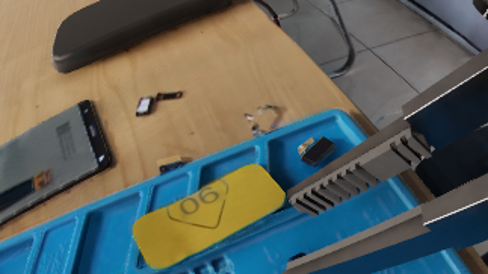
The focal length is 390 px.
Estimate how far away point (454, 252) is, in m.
0.146
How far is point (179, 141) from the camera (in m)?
0.206
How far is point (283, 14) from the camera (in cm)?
164.7
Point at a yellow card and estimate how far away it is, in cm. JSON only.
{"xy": [233, 194], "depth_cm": 17.0}
